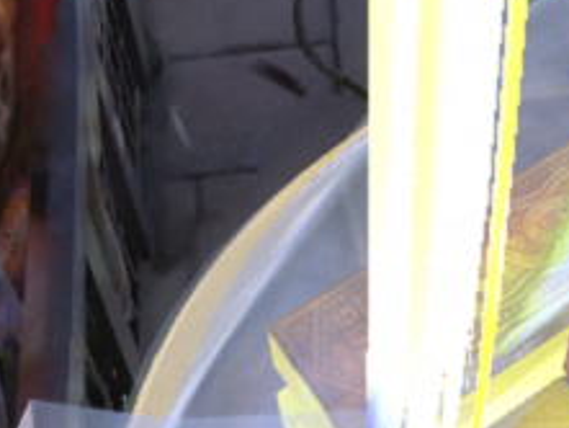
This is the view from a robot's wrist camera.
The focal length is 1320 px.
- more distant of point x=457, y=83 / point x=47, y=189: point x=47, y=189
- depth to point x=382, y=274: 20.7 centimeters
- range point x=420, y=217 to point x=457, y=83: 2.0 centimeters
